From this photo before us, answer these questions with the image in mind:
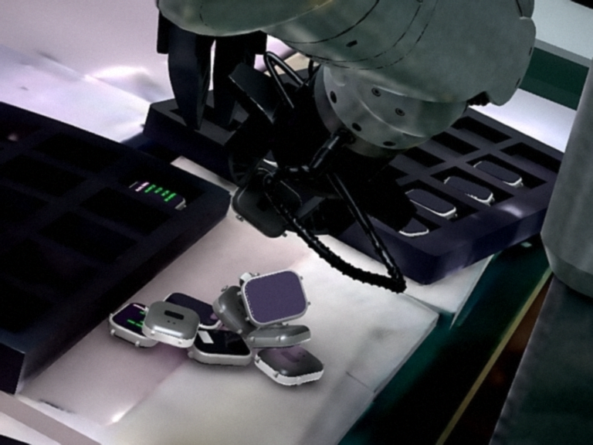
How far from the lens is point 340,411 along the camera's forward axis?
4.010 feet

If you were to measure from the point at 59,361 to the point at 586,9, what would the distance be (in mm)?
1504

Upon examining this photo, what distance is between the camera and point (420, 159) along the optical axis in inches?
65.39

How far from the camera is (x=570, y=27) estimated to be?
237.6cm

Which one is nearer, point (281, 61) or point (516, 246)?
point (281, 61)

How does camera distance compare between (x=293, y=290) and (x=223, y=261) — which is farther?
(x=223, y=261)

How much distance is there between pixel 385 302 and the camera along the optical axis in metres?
1.394

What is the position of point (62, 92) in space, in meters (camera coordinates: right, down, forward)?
(-0.221, -0.123, 1.657)

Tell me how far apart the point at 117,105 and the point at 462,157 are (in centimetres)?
33.3

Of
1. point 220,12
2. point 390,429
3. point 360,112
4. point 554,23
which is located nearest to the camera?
point 220,12

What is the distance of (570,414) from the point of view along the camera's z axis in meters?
1.112

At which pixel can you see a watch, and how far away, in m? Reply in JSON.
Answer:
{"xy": [291, 363], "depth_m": 1.224}

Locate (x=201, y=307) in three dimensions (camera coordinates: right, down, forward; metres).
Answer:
(-0.068, 0.061, 1.263)

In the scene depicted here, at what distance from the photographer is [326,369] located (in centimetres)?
126.2

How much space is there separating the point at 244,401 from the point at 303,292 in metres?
0.114

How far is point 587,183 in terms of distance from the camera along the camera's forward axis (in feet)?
3.409

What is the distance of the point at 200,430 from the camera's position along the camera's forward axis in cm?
113.2

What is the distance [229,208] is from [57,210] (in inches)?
8.31
